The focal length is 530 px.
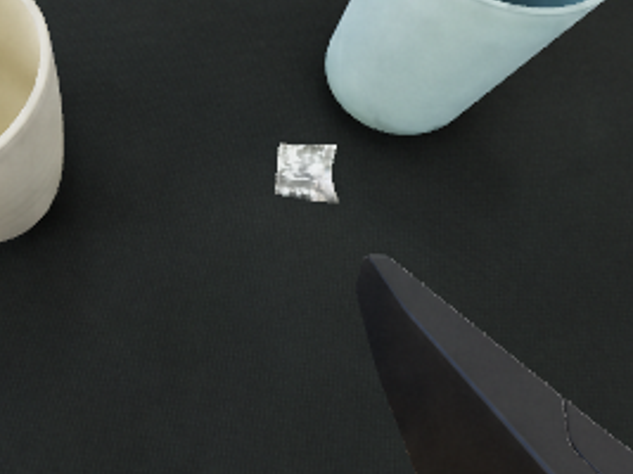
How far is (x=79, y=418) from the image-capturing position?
20.4 cm

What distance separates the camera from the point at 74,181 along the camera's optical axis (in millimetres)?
222

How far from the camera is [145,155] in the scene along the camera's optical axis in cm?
23.6

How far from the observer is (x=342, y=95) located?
252 mm

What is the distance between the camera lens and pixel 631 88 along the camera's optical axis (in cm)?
32.4

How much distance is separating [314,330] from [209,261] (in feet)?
0.161

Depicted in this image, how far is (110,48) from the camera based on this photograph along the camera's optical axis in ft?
0.798

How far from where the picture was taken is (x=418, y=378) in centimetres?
10.0

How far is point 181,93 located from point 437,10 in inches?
4.86

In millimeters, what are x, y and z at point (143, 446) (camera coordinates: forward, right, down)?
(209, -67, 76)

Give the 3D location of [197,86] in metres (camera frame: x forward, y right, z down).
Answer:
(0.253, -0.058, -0.075)

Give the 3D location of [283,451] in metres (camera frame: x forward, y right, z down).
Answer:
(0.226, -0.018, 0.076)

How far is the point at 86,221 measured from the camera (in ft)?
0.722

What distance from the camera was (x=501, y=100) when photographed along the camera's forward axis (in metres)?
0.300
